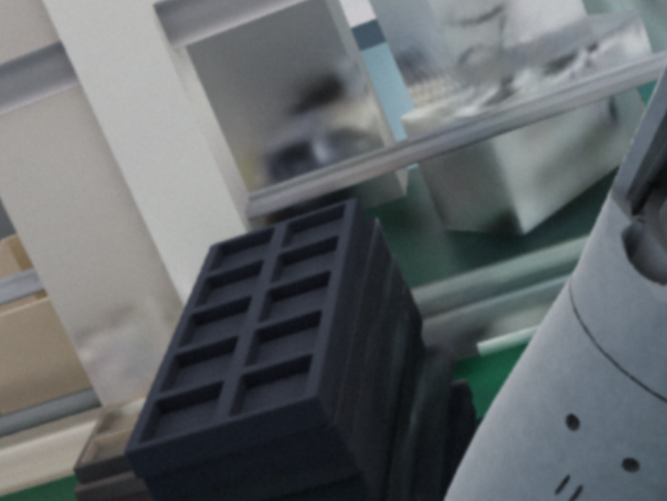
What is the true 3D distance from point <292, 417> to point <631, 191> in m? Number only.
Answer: 0.43
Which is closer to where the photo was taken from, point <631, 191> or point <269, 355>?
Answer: point <631, 191>
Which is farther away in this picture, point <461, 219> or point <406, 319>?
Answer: point <461, 219>
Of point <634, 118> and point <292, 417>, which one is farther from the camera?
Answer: point <634, 118>
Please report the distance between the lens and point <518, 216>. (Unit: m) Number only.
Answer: 2.07
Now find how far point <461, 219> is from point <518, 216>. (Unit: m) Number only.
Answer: 0.12
